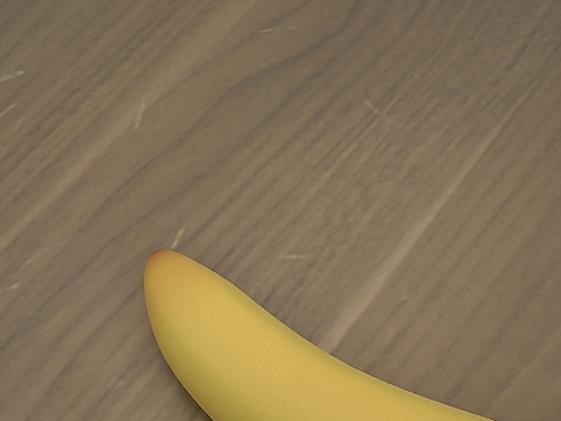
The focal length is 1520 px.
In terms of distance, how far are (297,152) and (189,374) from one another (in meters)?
0.113

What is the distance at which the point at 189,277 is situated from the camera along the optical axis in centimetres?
40.5

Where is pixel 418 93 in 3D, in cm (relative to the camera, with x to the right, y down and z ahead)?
(4.6, -3.8, 50.2)

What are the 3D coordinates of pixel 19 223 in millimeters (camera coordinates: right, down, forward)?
(-80, 4, 466)

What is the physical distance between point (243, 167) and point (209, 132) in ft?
0.068

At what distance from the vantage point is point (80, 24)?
538mm

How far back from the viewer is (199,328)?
1.281 feet

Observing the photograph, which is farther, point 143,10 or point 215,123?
point 143,10

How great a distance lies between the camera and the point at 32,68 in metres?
0.521

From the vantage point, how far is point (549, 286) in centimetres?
43.6

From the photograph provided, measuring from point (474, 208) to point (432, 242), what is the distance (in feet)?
0.065

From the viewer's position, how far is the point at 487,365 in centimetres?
41.6

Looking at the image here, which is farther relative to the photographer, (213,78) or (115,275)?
(213,78)

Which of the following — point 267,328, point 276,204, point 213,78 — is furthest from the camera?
point 213,78

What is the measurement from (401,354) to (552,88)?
126 mm

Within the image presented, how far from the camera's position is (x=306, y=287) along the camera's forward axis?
1.445 feet

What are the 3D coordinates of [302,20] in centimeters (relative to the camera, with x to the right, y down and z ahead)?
(0.8, -6.6, 53.4)

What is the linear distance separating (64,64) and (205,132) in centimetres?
6.2

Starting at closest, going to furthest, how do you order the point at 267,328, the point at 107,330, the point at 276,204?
the point at 267,328 → the point at 107,330 → the point at 276,204

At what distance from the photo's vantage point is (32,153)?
48.9cm

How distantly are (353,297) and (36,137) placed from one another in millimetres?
125

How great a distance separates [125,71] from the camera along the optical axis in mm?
518
